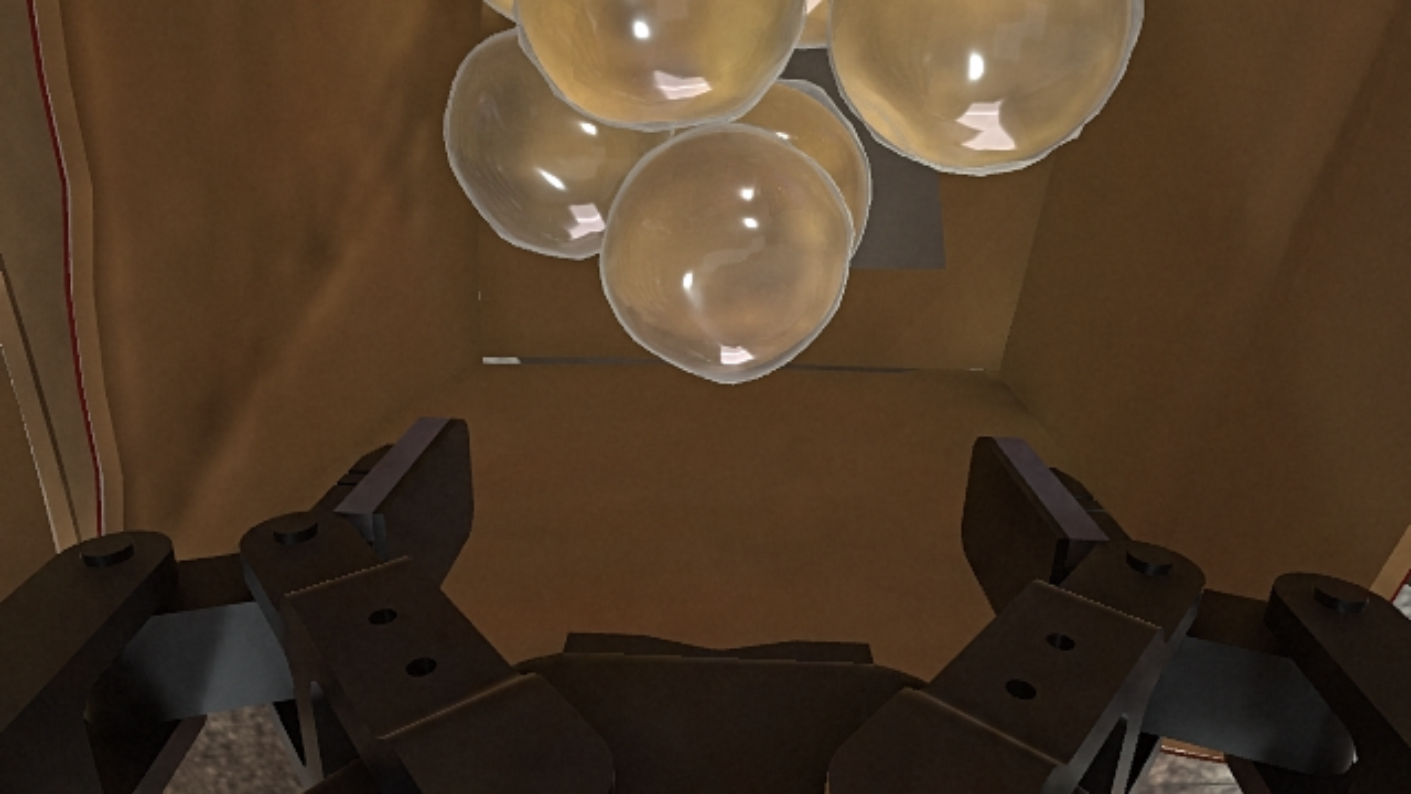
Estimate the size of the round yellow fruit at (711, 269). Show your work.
True span ~ 7.4 cm
Edges: (650, 351), (800, 152)
Span in pixels = sqrt((800 - 650)**2 + (351 - 152)**2) = 249 px
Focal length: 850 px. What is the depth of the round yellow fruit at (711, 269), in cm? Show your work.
Distance = focal length * true span / span in pixels = 850 * 7.4 / 249 = 25.3 cm
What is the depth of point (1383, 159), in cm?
19.1
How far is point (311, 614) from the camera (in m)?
0.08
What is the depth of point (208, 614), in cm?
9.5
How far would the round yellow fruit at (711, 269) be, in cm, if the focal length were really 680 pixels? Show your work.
Distance = focal length * true span / span in pixels = 680 * 7.4 / 249 = 20.2 cm
